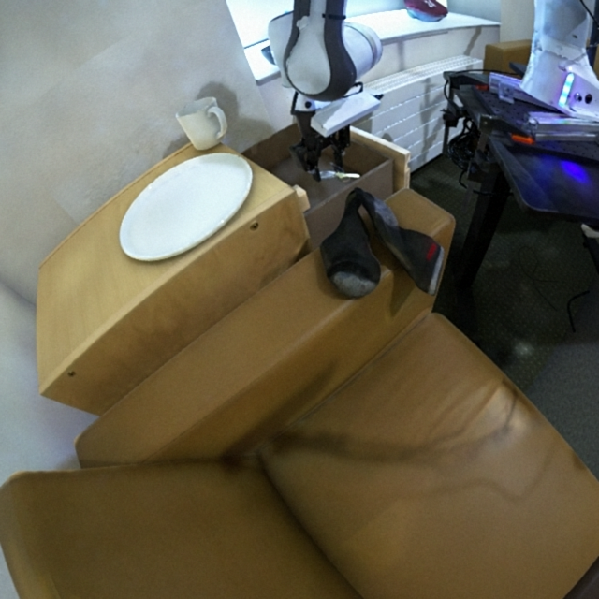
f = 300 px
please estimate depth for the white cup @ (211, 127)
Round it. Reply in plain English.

It's roughly 21 inches from the lens.

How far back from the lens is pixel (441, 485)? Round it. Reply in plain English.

16 inches, roughly.

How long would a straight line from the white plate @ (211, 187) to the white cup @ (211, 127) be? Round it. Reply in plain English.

It comes to 7 inches.

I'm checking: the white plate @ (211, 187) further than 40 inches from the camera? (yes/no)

No

